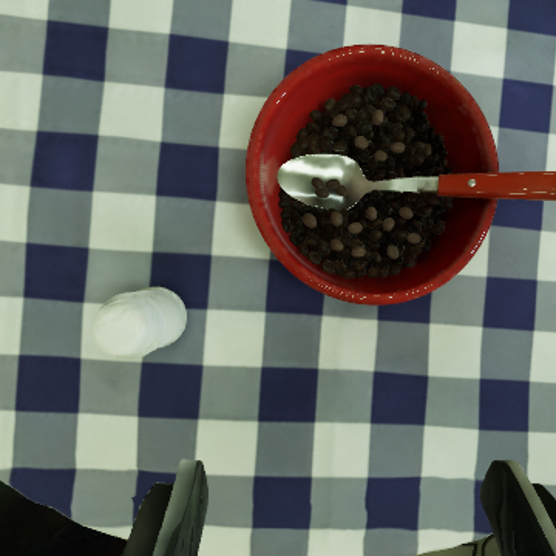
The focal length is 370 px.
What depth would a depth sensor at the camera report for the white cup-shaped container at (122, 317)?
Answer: The camera is 0.204m from the white cup-shaped container at (122, 317).
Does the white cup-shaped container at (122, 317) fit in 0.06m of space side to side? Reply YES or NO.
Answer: YES
